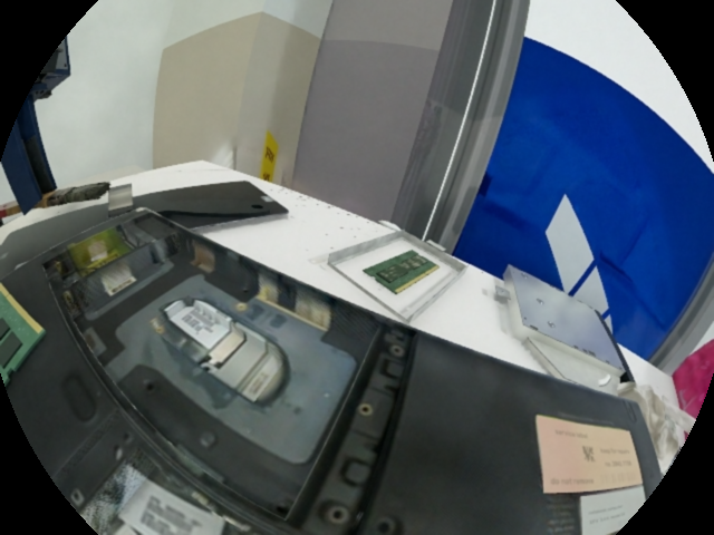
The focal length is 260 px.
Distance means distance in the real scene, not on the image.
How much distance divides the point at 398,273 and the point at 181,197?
8.15 inches

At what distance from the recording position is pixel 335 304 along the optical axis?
3.57 inches

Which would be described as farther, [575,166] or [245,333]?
[575,166]

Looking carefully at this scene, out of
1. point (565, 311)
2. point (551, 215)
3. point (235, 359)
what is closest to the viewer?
point (235, 359)

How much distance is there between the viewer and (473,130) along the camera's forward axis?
20.5cm

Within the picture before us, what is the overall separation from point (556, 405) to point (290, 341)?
0.326ft

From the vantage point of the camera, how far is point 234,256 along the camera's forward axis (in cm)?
9.8

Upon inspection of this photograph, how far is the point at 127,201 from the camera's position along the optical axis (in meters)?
0.15

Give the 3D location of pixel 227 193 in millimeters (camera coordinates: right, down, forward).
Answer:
(-128, -73, 223)

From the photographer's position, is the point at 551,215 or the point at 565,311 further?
the point at 551,215

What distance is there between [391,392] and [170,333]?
0.08m

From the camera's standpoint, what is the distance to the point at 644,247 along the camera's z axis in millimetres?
153

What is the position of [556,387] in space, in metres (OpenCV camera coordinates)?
(0.077, 0.046, 0.070)

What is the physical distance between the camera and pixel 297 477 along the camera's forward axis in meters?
0.05

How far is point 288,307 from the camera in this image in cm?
9.8

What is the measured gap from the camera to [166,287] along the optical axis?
0.09 metres

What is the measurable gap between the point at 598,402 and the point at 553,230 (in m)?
0.20
